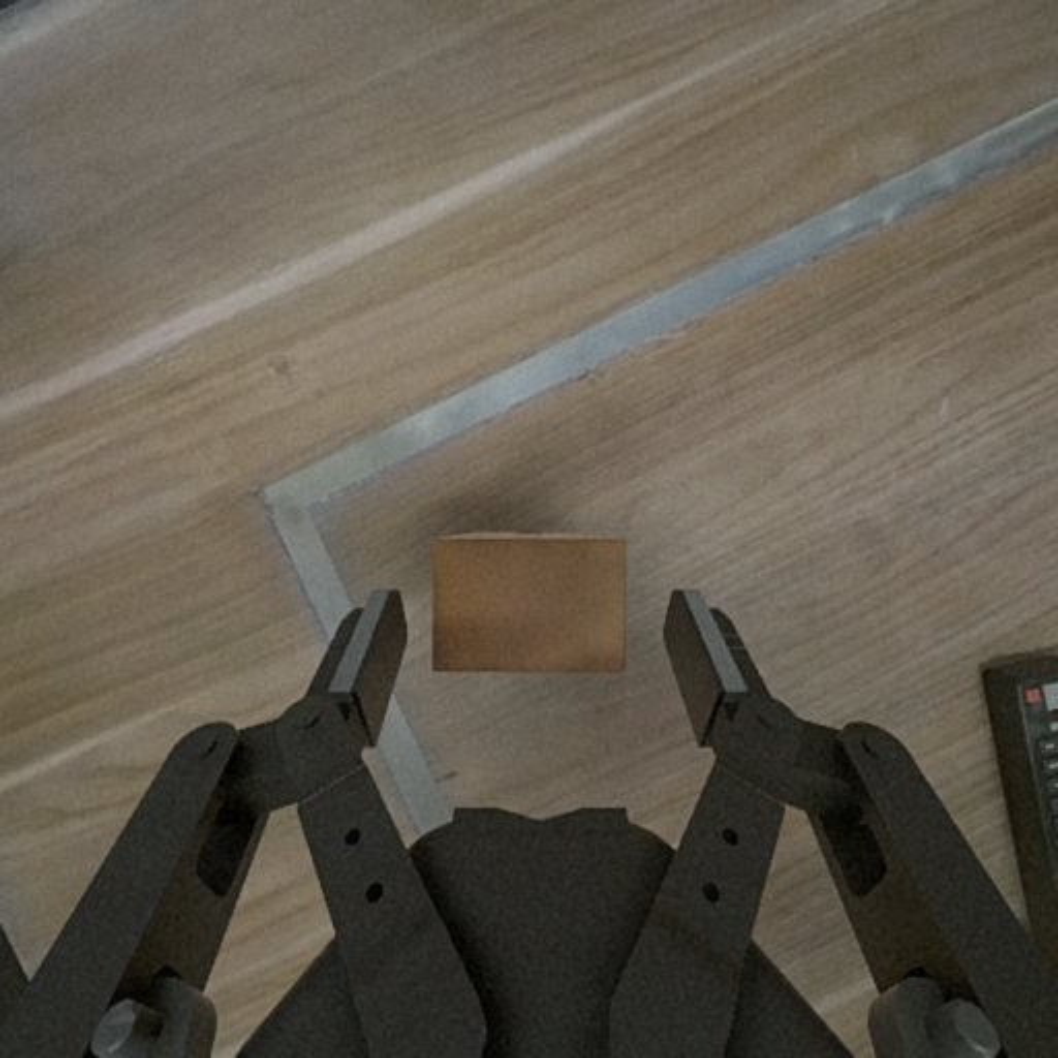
What's the orange brown block's width, in cm? Tell me briefly.
Answer:
Looks like 5.4 cm.
distance camera the orange brown block
Answer in cm. Tell me briefly.
Answer:
The orange brown block sits about 12.5 cm away.
